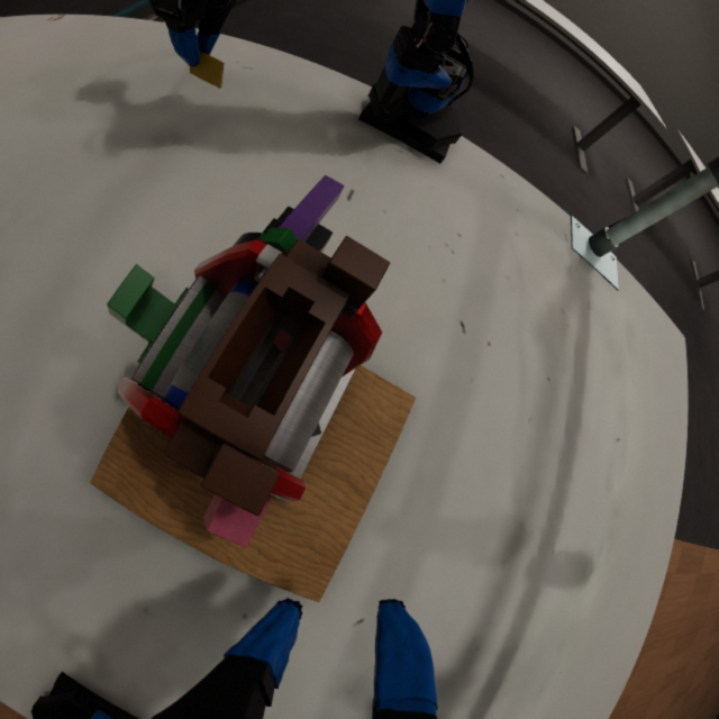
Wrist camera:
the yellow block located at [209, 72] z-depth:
0.224 m
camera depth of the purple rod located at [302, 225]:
0.129 m
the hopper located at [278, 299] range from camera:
0.105 m
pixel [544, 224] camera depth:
0.375 m
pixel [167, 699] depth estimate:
0.147 m
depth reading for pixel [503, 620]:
0.242 m
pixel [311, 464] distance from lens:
0.198 m
